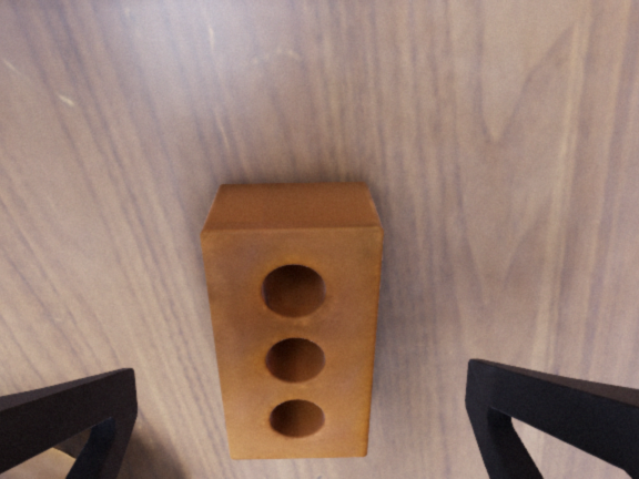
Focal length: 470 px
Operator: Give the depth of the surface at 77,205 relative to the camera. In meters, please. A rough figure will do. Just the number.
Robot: 0.17
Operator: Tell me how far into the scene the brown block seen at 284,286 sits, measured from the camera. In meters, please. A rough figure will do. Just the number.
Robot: 0.17
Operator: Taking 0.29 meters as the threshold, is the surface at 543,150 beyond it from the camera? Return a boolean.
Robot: false
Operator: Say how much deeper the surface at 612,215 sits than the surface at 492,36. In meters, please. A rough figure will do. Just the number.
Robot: 0.03
